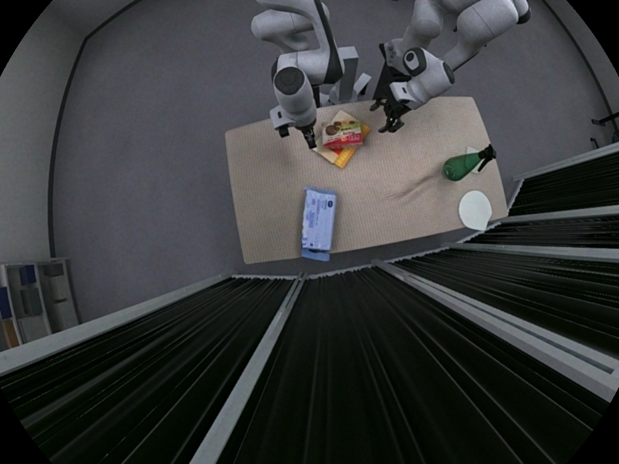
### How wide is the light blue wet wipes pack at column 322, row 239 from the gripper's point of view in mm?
107 mm.

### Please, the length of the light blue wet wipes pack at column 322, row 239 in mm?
253 mm.

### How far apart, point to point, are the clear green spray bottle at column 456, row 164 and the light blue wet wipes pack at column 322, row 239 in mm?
567 mm.

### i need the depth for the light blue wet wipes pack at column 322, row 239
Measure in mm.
824 mm.

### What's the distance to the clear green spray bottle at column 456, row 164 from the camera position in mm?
727 mm.

